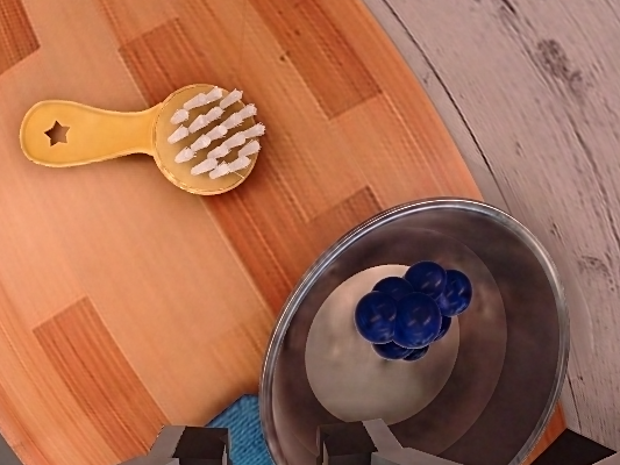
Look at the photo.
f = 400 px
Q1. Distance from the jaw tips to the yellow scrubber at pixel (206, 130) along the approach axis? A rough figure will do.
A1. about 5cm

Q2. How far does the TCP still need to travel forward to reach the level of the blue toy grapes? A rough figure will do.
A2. about 4cm

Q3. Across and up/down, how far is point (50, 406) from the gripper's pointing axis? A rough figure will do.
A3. left by 9cm, down by 2cm

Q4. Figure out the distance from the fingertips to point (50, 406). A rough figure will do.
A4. about 11cm

